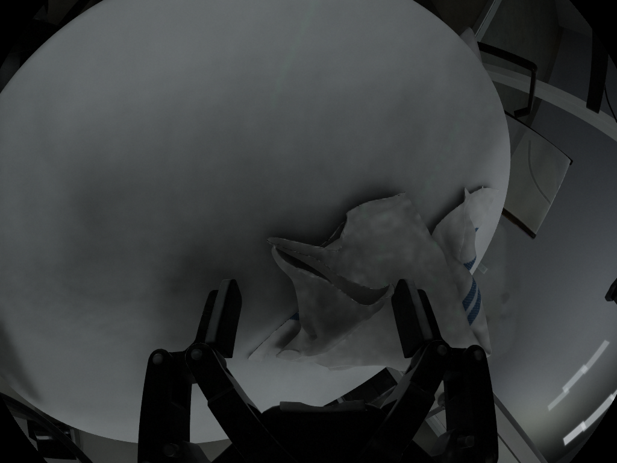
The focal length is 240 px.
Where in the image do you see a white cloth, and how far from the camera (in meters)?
(344, 296), 0.093 meters

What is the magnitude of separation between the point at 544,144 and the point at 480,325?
815 mm

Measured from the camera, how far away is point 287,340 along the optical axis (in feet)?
0.702

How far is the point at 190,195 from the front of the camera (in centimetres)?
9.7

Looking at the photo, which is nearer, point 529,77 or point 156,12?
point 156,12

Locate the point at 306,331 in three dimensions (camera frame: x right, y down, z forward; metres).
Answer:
(-0.001, 0.050, 0.114)

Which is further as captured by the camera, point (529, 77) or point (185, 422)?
point (529, 77)

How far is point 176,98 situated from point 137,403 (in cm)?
31.1

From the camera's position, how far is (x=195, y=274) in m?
0.123

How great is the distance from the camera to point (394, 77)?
0.107 m

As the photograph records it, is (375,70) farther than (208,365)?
Yes

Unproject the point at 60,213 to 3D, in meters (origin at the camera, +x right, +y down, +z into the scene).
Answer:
(-0.111, -0.008, 0.066)

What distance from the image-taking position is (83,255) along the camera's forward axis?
82 mm

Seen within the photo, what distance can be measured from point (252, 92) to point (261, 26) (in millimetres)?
29

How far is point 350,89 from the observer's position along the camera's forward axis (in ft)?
0.333

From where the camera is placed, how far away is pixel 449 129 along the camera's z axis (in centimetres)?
15.1

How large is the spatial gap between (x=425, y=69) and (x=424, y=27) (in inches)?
1.09

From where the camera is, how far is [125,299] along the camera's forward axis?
0.352ft
